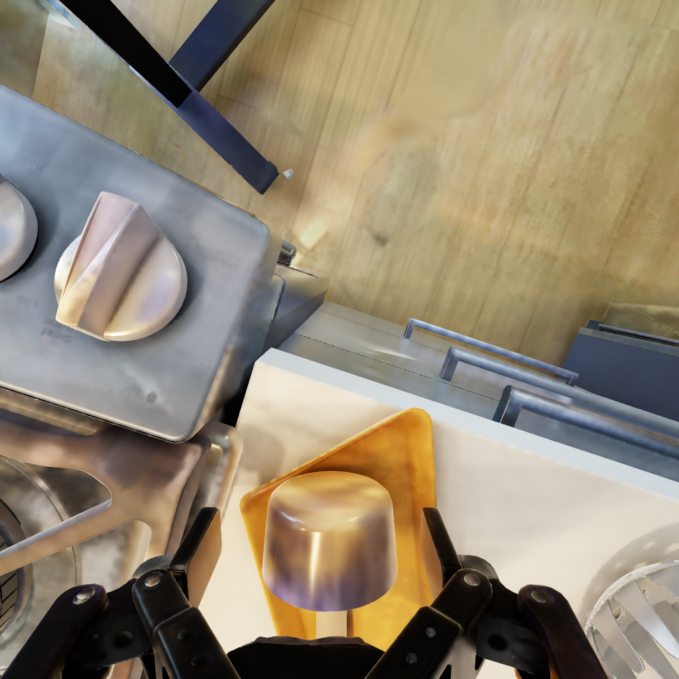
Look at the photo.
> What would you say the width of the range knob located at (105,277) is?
About 2.0 inches.
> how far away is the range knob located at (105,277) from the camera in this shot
About 5.8 inches.
